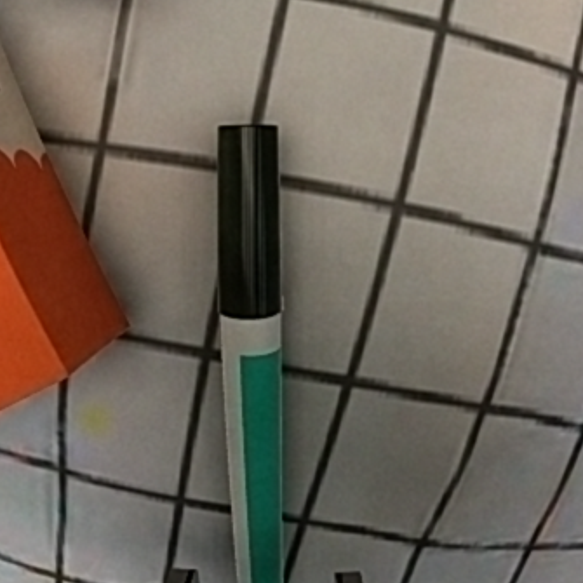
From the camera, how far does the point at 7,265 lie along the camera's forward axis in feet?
0.325

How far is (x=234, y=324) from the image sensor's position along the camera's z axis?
0.435ft

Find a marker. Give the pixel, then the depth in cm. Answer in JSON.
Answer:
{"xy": [246, 345], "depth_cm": 13.3}

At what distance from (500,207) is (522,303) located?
27 millimetres

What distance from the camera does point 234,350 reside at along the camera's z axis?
134 mm

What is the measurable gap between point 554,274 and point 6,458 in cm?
16.8

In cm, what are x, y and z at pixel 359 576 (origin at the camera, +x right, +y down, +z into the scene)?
(1.7, 7.3, 13.6)

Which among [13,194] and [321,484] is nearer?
[13,194]

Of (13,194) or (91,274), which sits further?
(91,274)

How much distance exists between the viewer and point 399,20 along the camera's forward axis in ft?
0.419

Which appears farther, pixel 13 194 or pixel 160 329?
pixel 160 329

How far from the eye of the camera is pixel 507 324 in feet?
0.483

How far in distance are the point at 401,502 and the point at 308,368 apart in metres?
0.052

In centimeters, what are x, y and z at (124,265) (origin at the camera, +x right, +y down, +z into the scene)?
(-4.2, -0.7, 14.3)

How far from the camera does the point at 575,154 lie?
5.33 inches

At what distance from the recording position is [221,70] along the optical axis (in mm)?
131

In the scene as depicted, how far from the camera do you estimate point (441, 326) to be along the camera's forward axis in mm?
147

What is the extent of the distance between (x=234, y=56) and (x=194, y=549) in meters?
0.141
